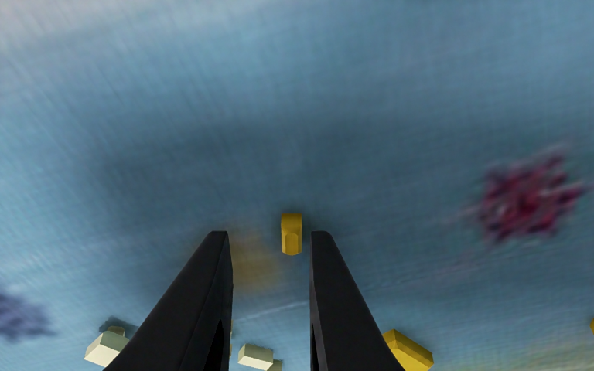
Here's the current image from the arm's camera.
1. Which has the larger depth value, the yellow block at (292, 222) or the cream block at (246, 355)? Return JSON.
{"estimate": "cream block"}
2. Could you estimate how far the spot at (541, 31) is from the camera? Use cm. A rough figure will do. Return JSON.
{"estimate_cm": 8}
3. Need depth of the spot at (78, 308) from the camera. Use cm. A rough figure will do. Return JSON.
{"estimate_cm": 13}
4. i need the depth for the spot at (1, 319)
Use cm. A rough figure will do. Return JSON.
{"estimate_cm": 13}
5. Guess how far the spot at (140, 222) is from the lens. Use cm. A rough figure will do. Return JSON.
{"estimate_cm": 11}
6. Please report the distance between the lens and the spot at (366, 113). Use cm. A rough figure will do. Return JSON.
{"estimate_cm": 9}
